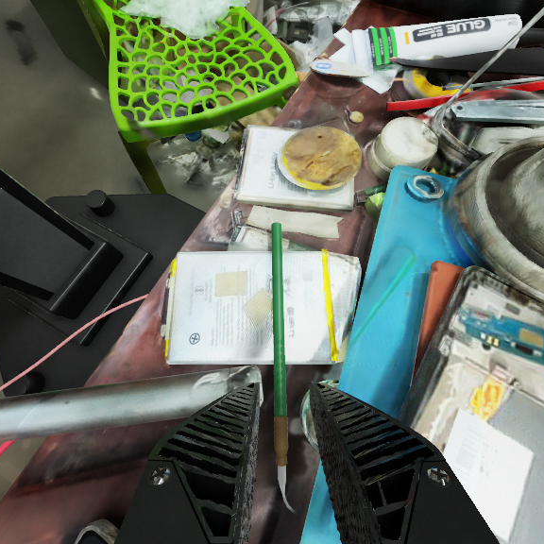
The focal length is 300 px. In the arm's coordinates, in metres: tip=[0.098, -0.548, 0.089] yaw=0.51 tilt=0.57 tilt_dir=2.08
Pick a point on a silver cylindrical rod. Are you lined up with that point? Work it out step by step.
Silver cylindrical rod: pixel (85, 400)
Going straight down, the gripper lands at: (281, 387)
Offset right in the image ~ -0.098 m
Offset up in the image ~ -0.007 m
Image right, in the arm's axes = (cos(yaw), sin(yaw)) = (cos(0.51), sin(0.51)) = (0.873, 0.488)
Image up, in the arm's axes = (-sin(yaw), cos(yaw)) = (-0.488, 0.873)
Move = offset right * image right + offset up * image up = -0.098 * (0.873, 0.488) + (-0.007) * (-0.488, 0.873) = (-0.082, -0.054) m
Target = tip + move = (0.098, -0.548) + (-0.082, -0.054) = (0.016, -0.602) m
Distance to move = sqrt((-0.082)**2 + (-0.054)**2) = 0.098 m
Lined up (within 0.02 m)? 0.098 >= 0.02, so no
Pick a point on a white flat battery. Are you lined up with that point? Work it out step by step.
White flat battery: pixel (226, 293)
Going straight down, the gripper lands at: (281, 387)
Offset right in the image ~ -0.031 m
Offset up in the image ~ 0.051 m
Image right, in the arm's axes = (cos(yaw), sin(yaw)) = (cos(0.51), sin(0.51)) = (0.873, 0.488)
Image up, in the arm's axes = (-sin(yaw), cos(yaw)) = (-0.488, 0.873)
Move = offset right * image right + offset up * image up = -0.031 * (0.873, 0.488) + 0.051 * (-0.488, 0.873) = (-0.052, 0.029) m
Target = tip + move = (0.098, -0.548) + (-0.052, 0.029) = (0.046, -0.519) m
Distance to move = sqrt((-0.052)**2 + 0.029**2) = 0.060 m
Lined up (within 0.02 m)? 0.060 >= 0.02, so no
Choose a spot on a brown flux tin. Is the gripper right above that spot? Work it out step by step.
Brown flux tin: pixel (316, 164)
Going straight down, the gripper lands at: (281, 387)
Offset right in the image ~ 0.026 m
Offset up in the image ~ 0.141 m
Image right, in the arm's axes = (cos(yaw), sin(yaw)) = (cos(0.51), sin(0.51)) = (0.873, 0.488)
Image up, in the arm's axes = (-sin(yaw), cos(yaw)) = (-0.488, 0.873)
Move = offset right * image right + offset up * image up = 0.026 * (0.873, 0.488) + 0.141 * (-0.488, 0.873) = (-0.046, 0.136) m
Target = tip + move = (0.098, -0.548) + (-0.046, 0.136) = (0.052, -0.412) m
Distance to move = sqrt((-0.046)**2 + 0.136**2) = 0.144 m
Lined up (within 0.02 m)? 0.144 >= 0.02, so no
